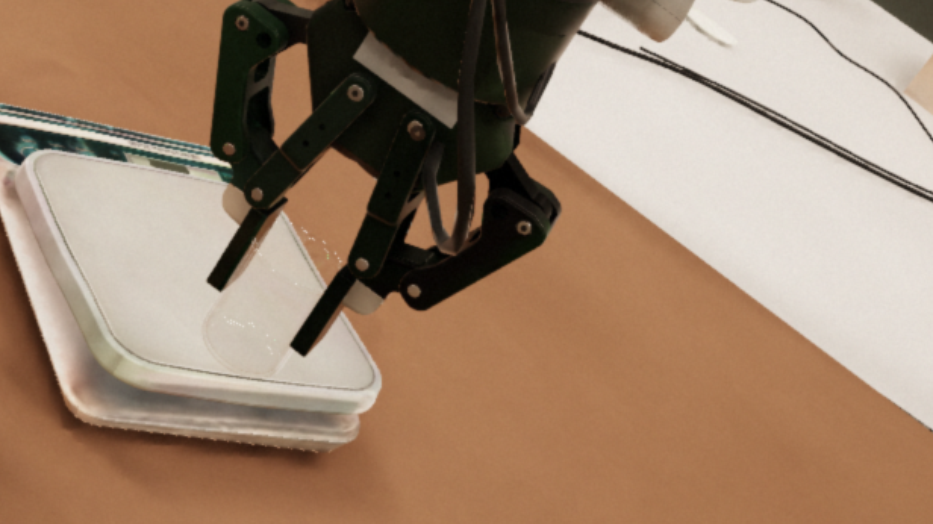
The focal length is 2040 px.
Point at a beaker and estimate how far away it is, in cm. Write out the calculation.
Location: (258, 323)
Edges: (227, 369), (310, 230)
Size in pixels = √((310 − 227)² + (369 − 230)²) = 162 px
Actual size ≈ 5.9 cm
Depth = focal length × actual size ÷ size in pixels = 2040 × 5.9 ÷ 162 = 74.3 cm
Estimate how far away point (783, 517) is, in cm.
106.1
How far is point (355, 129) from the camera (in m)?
0.711
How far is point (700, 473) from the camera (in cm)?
105.5
